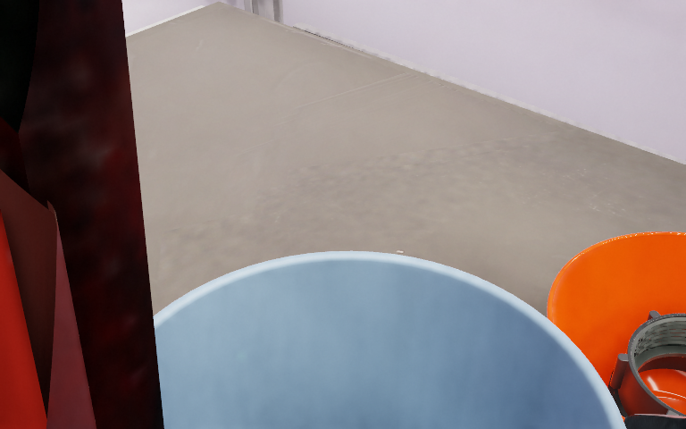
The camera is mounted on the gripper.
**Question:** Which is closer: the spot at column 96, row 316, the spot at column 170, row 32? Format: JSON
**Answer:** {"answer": "spot at column 96, row 316"}

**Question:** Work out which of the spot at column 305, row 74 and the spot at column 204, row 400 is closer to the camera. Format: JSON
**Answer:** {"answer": "spot at column 204, row 400"}

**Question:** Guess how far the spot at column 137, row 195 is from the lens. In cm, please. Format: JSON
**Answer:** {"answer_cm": 2.0}

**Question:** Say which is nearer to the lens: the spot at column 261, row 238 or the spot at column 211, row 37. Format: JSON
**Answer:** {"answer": "spot at column 261, row 238"}

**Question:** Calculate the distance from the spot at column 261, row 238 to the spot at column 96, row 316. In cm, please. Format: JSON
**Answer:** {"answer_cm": 38.2}

